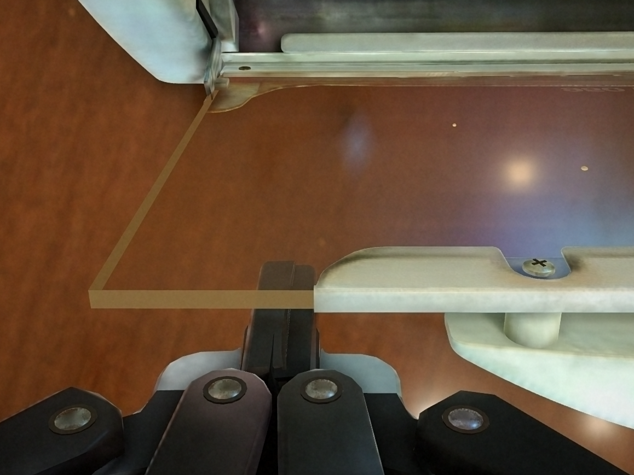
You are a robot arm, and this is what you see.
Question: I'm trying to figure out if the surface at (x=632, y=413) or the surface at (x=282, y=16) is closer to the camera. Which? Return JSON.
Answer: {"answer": "surface at (x=632, y=413)"}

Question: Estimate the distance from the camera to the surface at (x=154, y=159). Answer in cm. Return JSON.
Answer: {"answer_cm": 30.6}

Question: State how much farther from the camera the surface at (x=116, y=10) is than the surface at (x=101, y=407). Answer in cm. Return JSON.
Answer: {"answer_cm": 11.6}

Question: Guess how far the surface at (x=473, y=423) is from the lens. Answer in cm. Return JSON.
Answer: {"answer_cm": 9.1}

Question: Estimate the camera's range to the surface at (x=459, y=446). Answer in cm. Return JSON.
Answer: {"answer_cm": 8.8}

